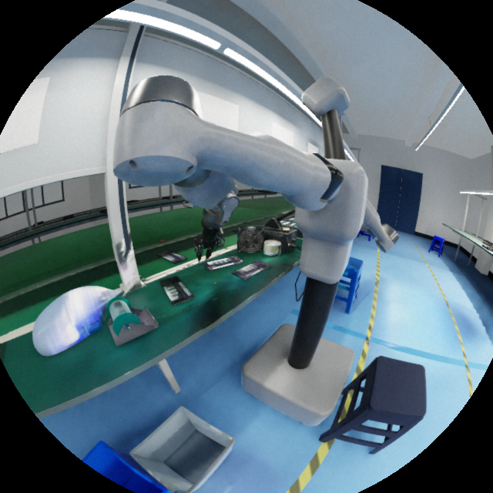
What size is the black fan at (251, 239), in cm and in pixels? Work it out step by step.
Physical size ~ 13.3 cm
Edges: (237, 239), (264, 239)
Apparent size = 264 - 237 = 27 px
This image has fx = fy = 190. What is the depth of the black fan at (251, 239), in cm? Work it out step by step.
Distance from the camera = focal length * physical size / apparent size = 190 * 13.3 / 27 = 93.6 cm
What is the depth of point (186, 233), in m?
1.197
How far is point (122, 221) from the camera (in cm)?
47.4
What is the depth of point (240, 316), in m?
1.540
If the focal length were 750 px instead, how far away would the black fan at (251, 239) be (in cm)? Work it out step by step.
Distance from the camera = focal length * physical size / apparent size = 750 * 13.3 / 27 = 369.4 cm
